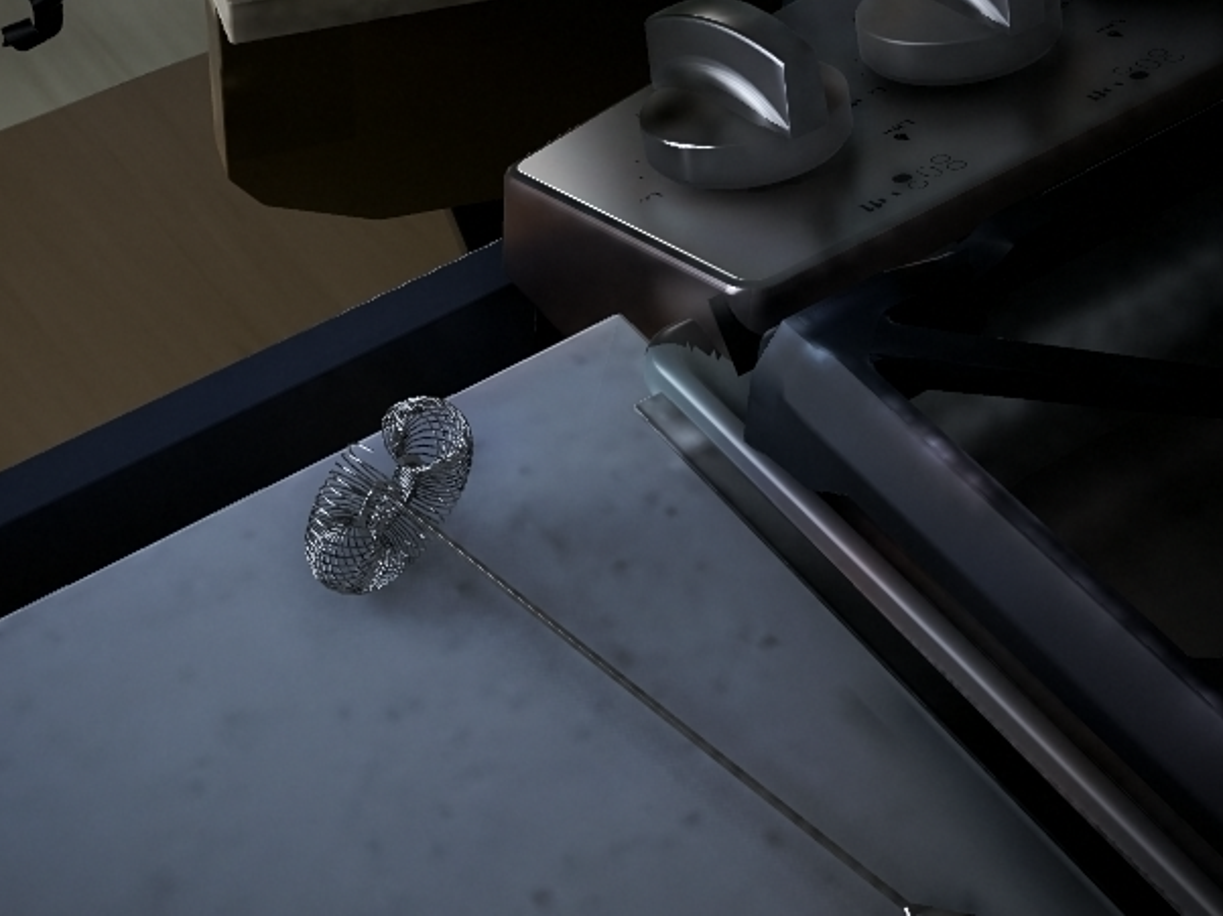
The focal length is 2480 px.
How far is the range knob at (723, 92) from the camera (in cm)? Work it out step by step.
Real span ≈ 4.8 cm
Edges: (654, 92), (848, 92)
Span in pixels = 848 - 654 = 194 px
Distance from the camera = focal length · real span / span in pixels = 2480 · 4.8 / 194 = 61.4 cm
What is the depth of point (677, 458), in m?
0.56
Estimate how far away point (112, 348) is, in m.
1.82
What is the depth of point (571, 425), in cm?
56.2
